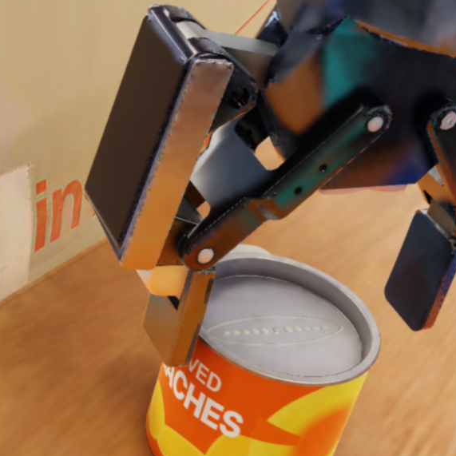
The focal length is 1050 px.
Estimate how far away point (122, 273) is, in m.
0.42
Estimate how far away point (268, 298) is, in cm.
34.9
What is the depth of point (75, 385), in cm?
36.0
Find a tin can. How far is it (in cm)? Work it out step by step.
Pixel: (199, 442)
Opposite edges: (147, 411), (336, 446)
Size in pixels = sqrt((336 - 147)^2 + (446 - 411)^2) = 192 px
Real size ≈ 6.2 cm
Depth = focal length * real size / size in pixels = 1050 * 6.2 / 192 = 33.9 cm
